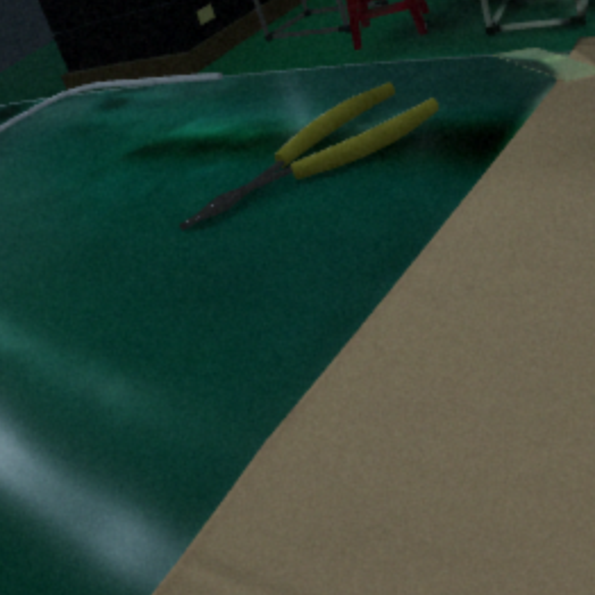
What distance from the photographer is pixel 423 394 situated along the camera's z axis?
163 millimetres

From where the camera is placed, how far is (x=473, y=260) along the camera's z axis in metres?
0.195

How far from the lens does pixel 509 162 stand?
0.229 metres

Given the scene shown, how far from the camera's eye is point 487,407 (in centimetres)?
15.2

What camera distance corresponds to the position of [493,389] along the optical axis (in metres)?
0.155

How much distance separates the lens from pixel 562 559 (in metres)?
0.115

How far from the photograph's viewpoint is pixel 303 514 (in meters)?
0.148

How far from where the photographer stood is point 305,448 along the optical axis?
164mm

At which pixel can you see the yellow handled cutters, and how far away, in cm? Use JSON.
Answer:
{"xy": [414, 114], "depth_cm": 27.2}
